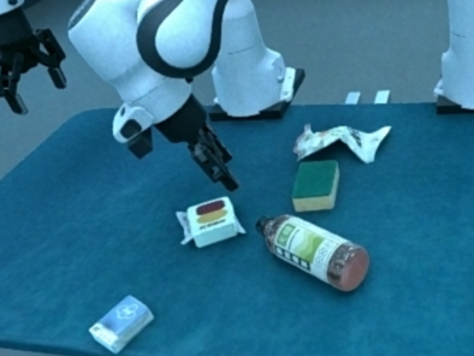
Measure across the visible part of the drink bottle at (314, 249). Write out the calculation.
Actual size ≈ 6.3 cm
Endpoints: (304, 270), (325, 229)
Size in pixels = √((325 − 304)² + (270 − 229)²) = 46 px
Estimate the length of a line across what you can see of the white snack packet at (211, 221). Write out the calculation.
Actual size ≈ 8.5 cm
Endpoints: (184, 230), (234, 214)
Size in pixels = √((234 − 184)² + (230 − 214)²) = 52 px
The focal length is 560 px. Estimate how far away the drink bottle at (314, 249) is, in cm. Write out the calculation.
Distance = focal length × actual size / size in pixels = 560 × 6.3 / 46 = 76.7 cm
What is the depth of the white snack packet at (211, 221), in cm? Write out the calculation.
Distance = focal length × actual size / size in pixels = 560 × 8.5 / 52 = 91.5 cm
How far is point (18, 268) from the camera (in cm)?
94.9
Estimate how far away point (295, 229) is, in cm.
80.4
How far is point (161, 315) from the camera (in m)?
0.801
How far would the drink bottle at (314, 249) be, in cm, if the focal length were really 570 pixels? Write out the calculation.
Distance = focal length × actual size / size in pixels = 570 × 6.3 / 46 = 78.1 cm
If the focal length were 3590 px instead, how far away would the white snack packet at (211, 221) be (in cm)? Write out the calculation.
Distance = focal length × actual size / size in pixels = 3590 × 8.5 / 52 = 586.8 cm
